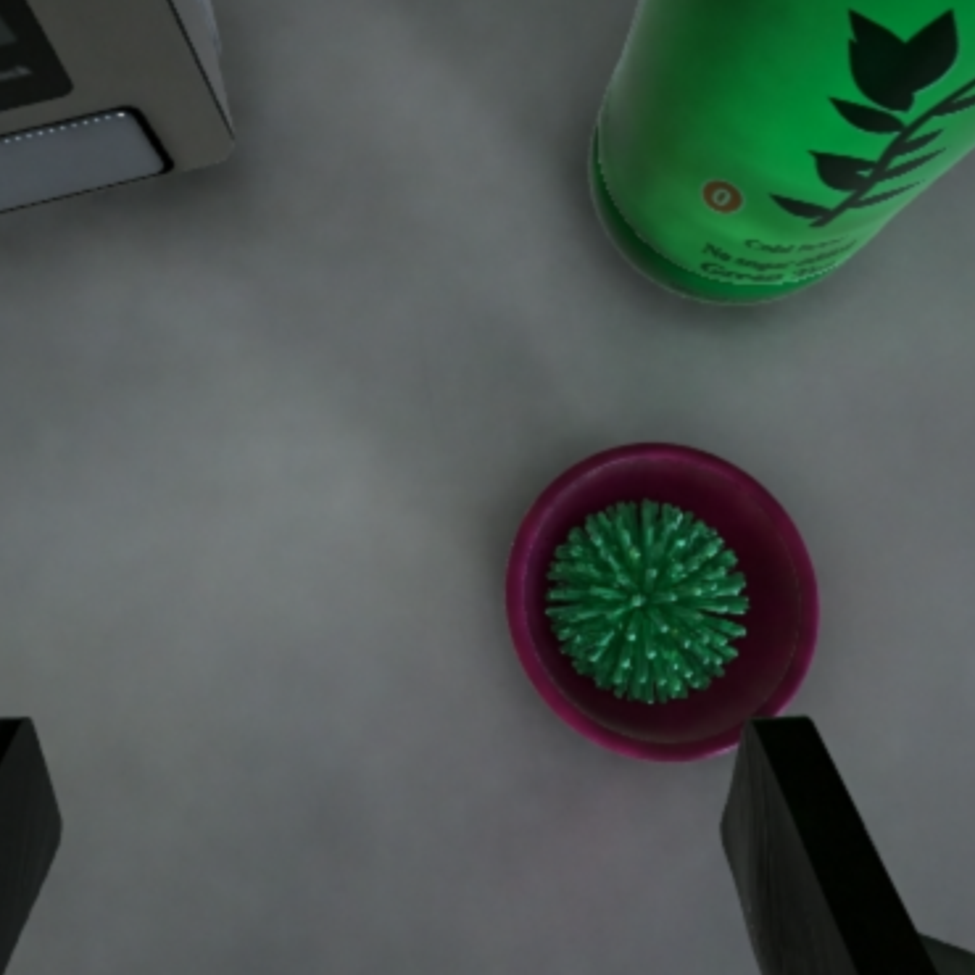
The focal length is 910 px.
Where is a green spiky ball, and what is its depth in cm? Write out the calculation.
Location: (617, 562)
Opposite edges: (556, 589), (742, 612)
Span in pixels = sqrt((742 - 556)^2 + (612 - 589)^2) = 187 px
Real span: about 3.9 cm
Depth = focal length * real span / span in pixels = 910 * 3.9 / 187 = 19.0 cm
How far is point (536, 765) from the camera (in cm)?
20.0
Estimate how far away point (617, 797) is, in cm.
19.8
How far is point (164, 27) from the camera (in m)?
0.15
